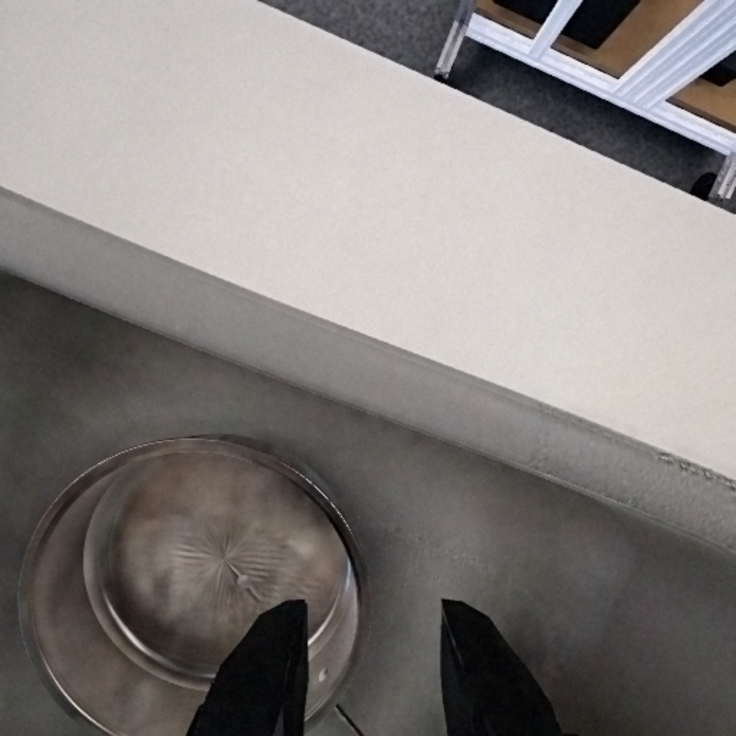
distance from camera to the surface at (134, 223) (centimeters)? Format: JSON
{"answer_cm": 8.8}

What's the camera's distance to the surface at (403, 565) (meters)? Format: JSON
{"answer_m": 0.165}

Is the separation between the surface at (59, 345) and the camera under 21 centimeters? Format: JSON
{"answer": true}

